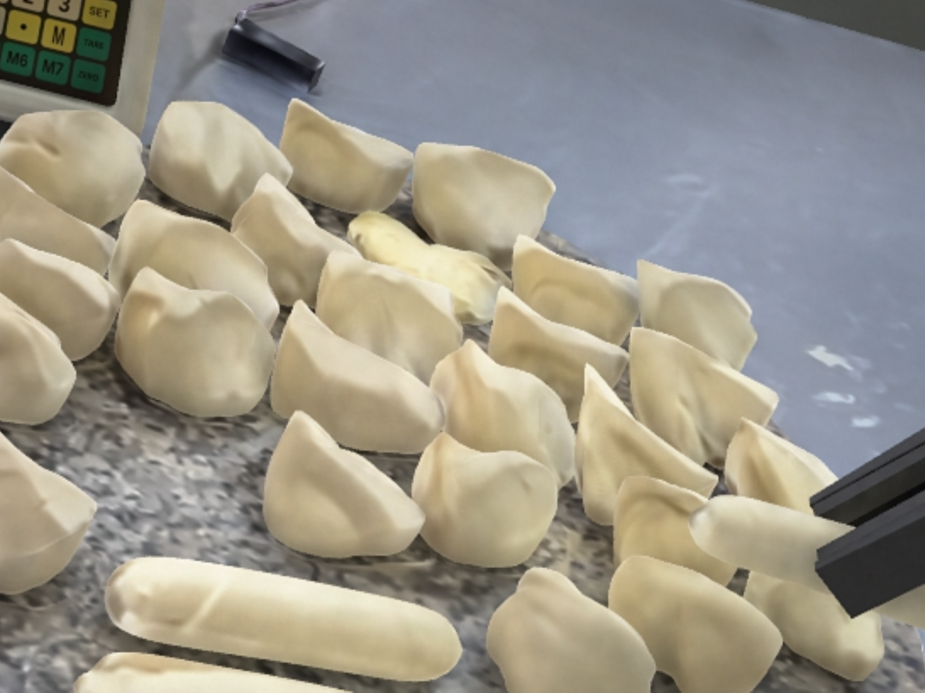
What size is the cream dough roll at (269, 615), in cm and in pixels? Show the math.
Actual size ≈ 11.5 cm
Edges: (105, 590), (460, 646)
Size in the image = √((460 − 105)² + (646 − 590)²) = 359 px
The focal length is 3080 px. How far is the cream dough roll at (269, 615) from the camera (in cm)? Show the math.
Distance = focal length × actual size / size in the image = 3080 × 11.5 / 359 = 98.7 cm
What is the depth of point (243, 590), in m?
0.950
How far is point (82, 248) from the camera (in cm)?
108.5
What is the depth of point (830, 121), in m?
1.557
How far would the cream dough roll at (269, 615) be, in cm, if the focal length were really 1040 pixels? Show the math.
Distance = focal length × actual size / size in the image = 1040 × 11.5 / 359 = 33.3 cm
